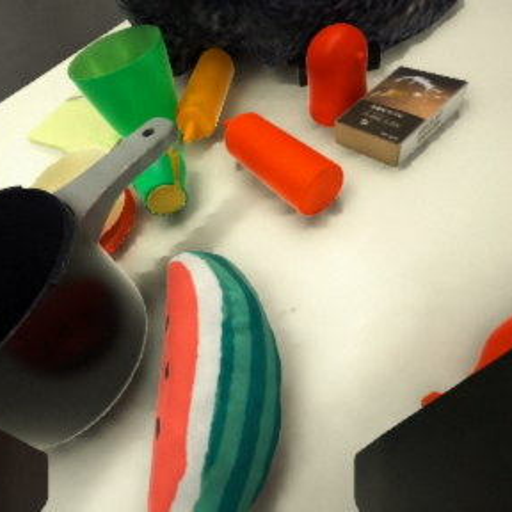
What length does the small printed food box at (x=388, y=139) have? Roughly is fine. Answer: ~8 cm
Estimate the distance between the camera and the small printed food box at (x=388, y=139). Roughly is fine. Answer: ~21 cm
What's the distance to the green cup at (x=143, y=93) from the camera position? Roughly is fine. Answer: ~24 cm
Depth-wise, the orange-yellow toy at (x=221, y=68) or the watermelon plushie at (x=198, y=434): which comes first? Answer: the watermelon plushie
